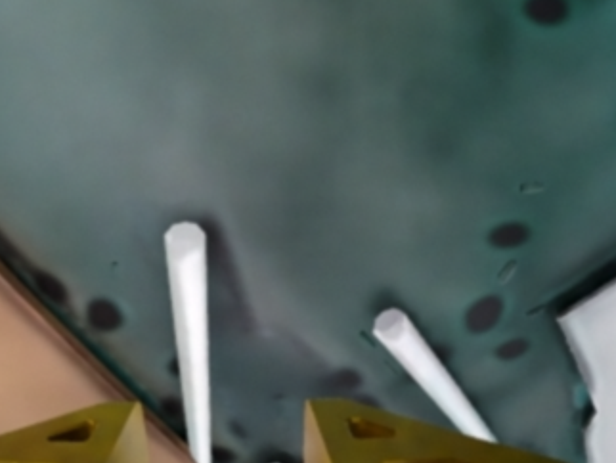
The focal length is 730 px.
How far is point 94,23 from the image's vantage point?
9.1 cm

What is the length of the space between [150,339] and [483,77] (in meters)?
0.07

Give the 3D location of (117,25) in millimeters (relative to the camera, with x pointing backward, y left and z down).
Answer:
(-92, 25, -28)

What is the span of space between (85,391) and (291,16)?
0.07 metres

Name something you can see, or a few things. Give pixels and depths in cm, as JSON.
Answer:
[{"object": "white tapered stick", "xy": [190, 358], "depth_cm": 11.3}]

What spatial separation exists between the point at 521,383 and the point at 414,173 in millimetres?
51

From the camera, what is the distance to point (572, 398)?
0.14 metres

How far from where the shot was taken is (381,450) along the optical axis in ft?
0.25

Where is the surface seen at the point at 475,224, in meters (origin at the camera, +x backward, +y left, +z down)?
(-0.113, -0.027, -0.001)

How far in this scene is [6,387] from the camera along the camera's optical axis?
0.373 ft

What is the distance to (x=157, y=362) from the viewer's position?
12.0 centimetres

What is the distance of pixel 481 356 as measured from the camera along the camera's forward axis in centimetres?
12.8

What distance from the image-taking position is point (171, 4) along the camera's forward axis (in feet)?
0.30

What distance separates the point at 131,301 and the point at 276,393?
0.03 metres

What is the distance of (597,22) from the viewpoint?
0.10 meters
